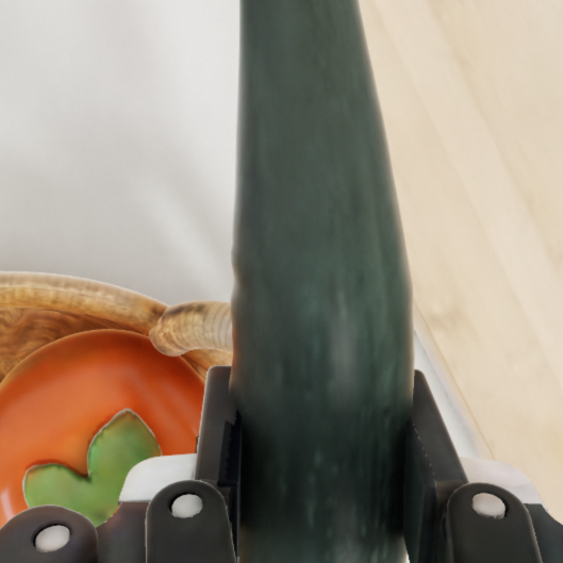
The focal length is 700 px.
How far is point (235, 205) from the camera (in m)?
0.131
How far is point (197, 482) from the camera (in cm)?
10.7
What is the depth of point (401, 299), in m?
0.125
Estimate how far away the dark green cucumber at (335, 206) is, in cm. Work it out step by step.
Real span ≈ 3.0 cm
Edge pixels: (233, 207), (398, 206)
Span in the image = √((398 − 233)² + (207 − 206)²) = 165 px
Depth = focal length × real span / span in the image = 700 × 3.0 / 165 = 12.7 cm
